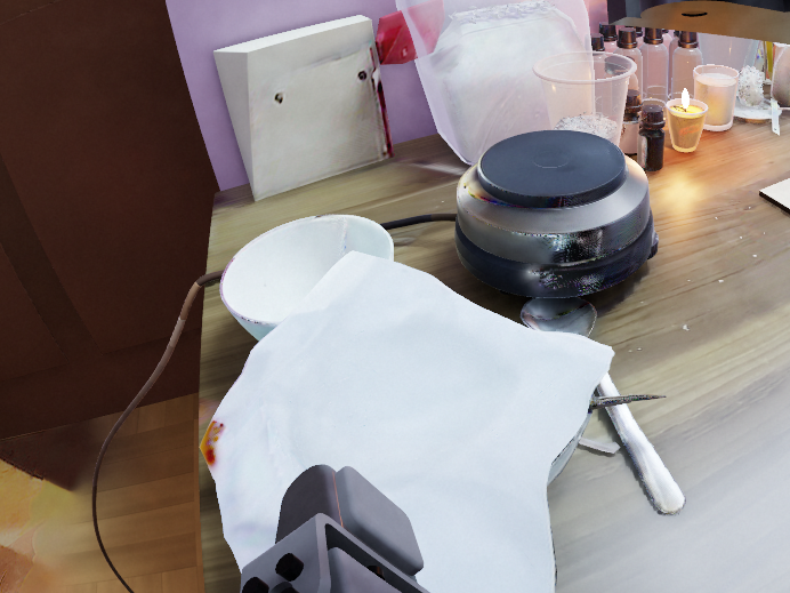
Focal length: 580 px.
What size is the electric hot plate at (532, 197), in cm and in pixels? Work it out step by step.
Physical size: about 13.5 cm
Edges: (456, 214), (652, 214)
Size in pixels = 652 - 456 = 196 px
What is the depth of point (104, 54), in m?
0.902
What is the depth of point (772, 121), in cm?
60.4
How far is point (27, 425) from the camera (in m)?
1.178
